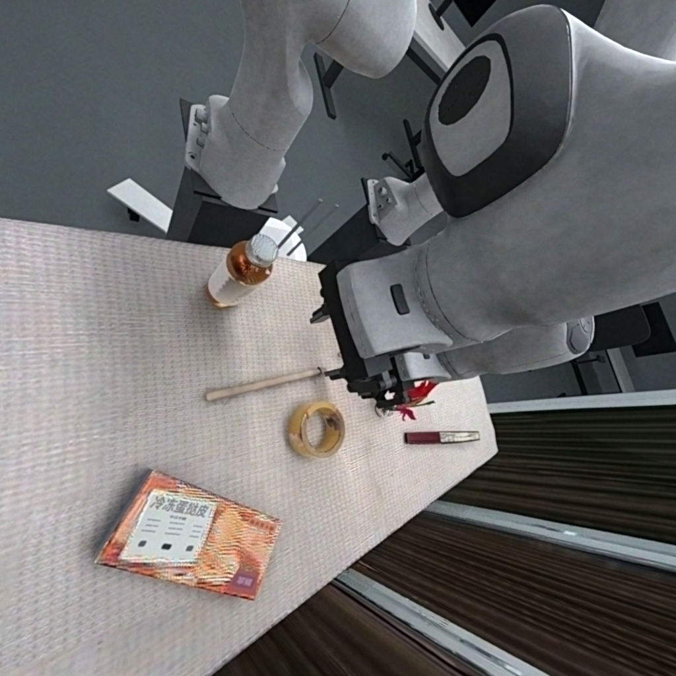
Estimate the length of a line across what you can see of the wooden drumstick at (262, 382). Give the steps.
Real span ≈ 23.4 cm
Edges: (204, 397), (325, 368)
Apparent span = √((325 - 204)² + (397 - 368)²) = 124 px
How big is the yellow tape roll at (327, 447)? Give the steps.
Real span ≈ 10.7 cm
Edges: (287, 429), (345, 429)
Apparent span = 345 - 287 = 58 px
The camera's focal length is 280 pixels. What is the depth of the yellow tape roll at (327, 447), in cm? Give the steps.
Depth = focal length × real span / apparent span = 280 × 10.7 / 58 = 51.7 cm
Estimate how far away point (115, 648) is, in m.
0.311
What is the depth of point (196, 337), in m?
0.448
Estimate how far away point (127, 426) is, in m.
0.366
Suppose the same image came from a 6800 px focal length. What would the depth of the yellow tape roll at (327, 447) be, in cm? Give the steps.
Depth = focal length × real span / apparent span = 6800 × 10.7 / 58 = 1254.5 cm
